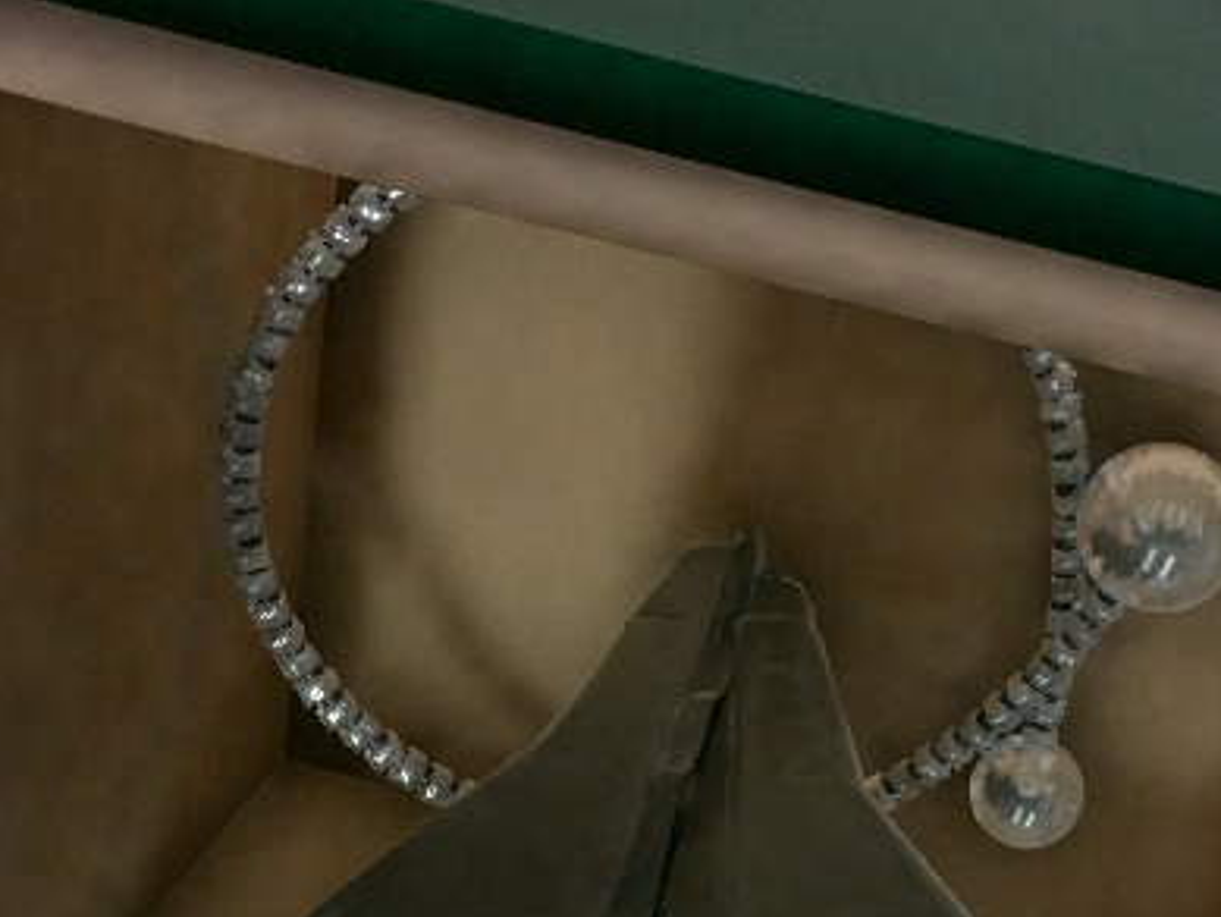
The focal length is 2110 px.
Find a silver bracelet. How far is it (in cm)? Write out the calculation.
Pixel: (1150, 532)
Opposite edges: (993, 837), (1135, 445)
Size in pixels = √((1135 − 993)² + (837 − 445)²) = 417 px
True size ≈ 2.9 cm
Depth = focal length × true size / size in pixels = 2110 × 2.9 / 417 = 14.7 cm
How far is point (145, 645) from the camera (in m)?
0.13
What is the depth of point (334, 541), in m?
0.15
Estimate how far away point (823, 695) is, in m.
0.12
